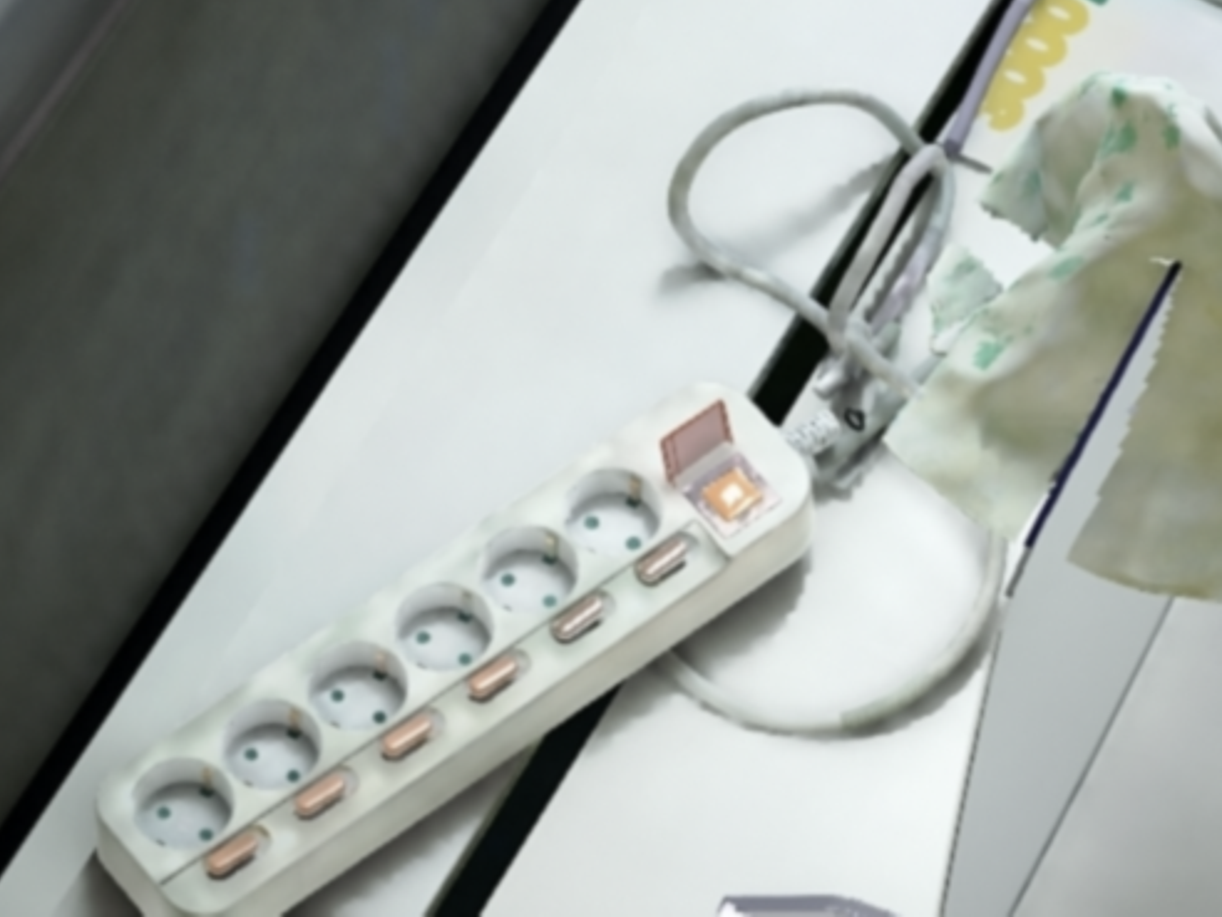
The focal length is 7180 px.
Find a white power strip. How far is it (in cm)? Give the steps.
Location: (301, 806)
Edge pixels: (124, 890), (831, 413)
Apparent span = √((831 − 124)² + (890 − 413)²) = 853 px
Real span ≈ 34.8 cm
Distance = focal length × real span / apparent span = 7180 × 34.8 / 853 = 292.9 cm
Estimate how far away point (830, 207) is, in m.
2.95
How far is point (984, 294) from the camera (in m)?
2.53
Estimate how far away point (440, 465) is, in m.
2.88
